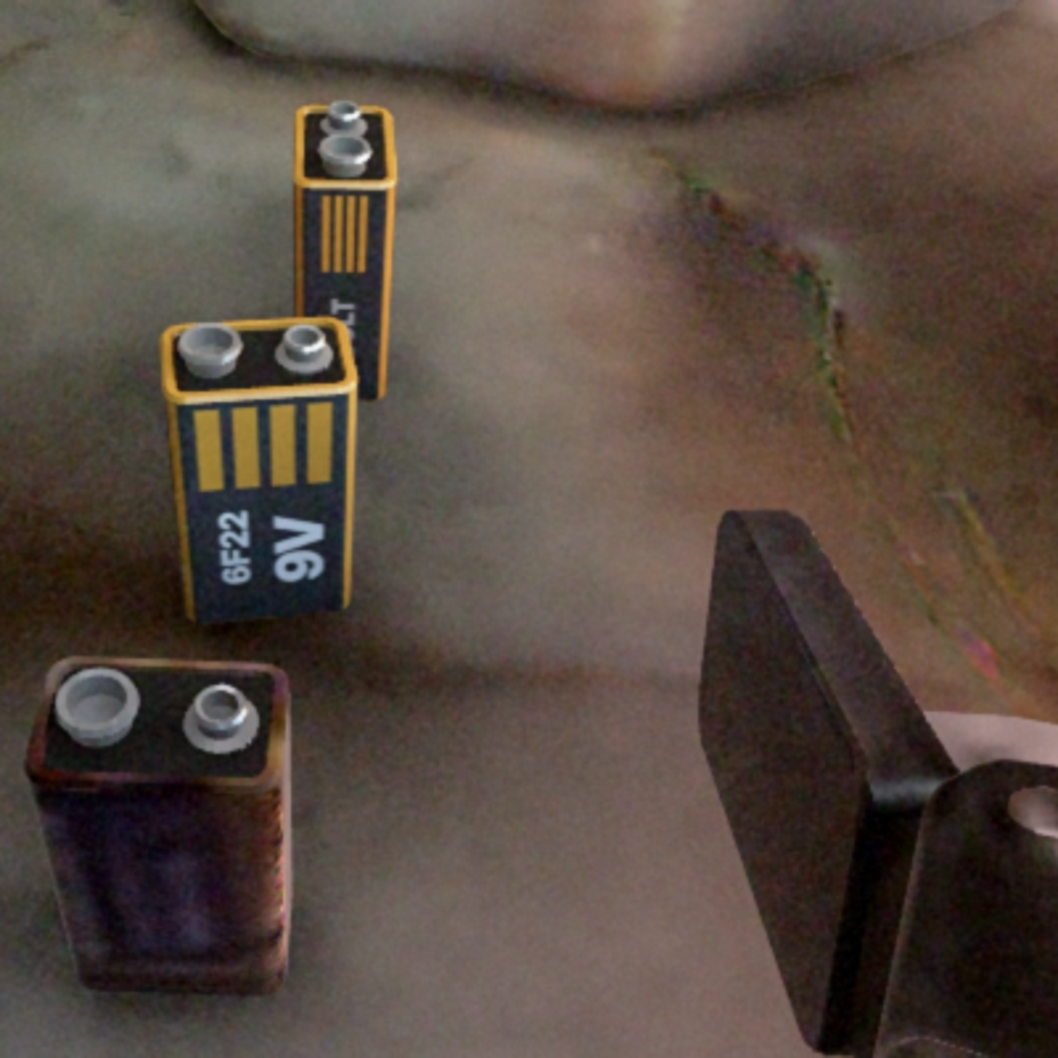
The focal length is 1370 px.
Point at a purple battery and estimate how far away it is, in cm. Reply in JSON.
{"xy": [157, 829], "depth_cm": 14.1}
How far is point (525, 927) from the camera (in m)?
0.177
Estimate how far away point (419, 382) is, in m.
0.255
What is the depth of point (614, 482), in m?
0.238
